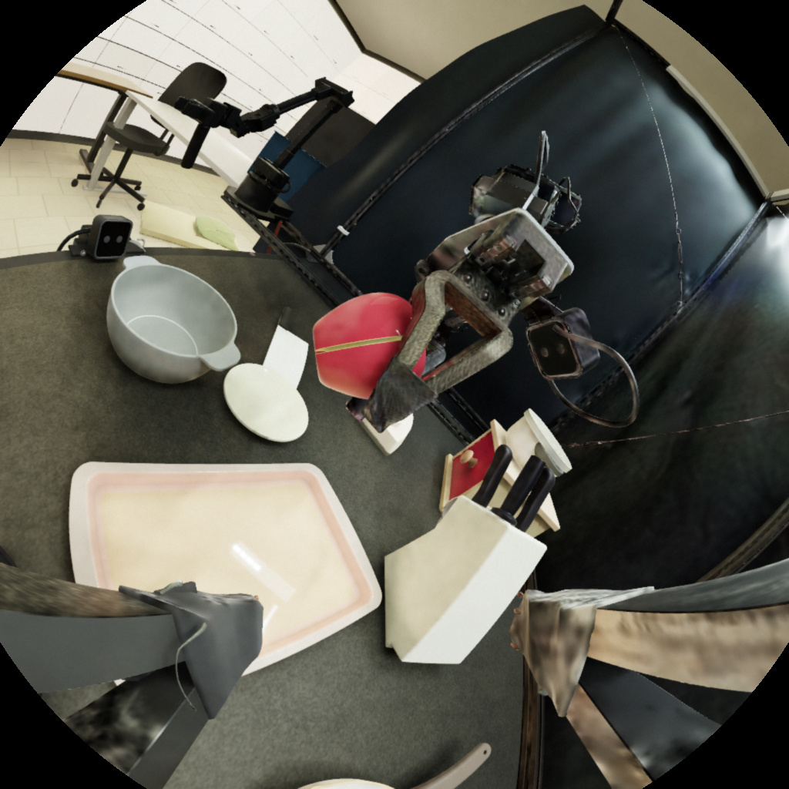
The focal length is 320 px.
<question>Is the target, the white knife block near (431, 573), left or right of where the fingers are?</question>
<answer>right</answer>
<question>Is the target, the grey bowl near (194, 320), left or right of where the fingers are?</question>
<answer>left</answer>
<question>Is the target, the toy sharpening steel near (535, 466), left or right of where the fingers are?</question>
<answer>right</answer>
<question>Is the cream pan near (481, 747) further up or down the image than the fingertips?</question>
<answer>down</answer>
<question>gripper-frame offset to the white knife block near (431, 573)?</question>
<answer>right: 3.1 cm, down: 7.4 cm and forward: 18.4 cm</answer>
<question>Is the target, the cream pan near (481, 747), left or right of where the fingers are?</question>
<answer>right</answer>
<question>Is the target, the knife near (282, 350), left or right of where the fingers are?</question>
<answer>left</answer>
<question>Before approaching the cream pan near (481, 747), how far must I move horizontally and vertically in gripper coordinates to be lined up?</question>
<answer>right: 7.2 cm and down: 22.6 cm</answer>
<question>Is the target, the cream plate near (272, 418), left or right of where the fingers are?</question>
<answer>left</answer>
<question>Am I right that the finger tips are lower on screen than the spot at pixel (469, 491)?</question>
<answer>yes</answer>
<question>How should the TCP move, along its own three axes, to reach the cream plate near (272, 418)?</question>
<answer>left: 12.1 cm, up: 5.5 cm and forward: 24.3 cm</answer>
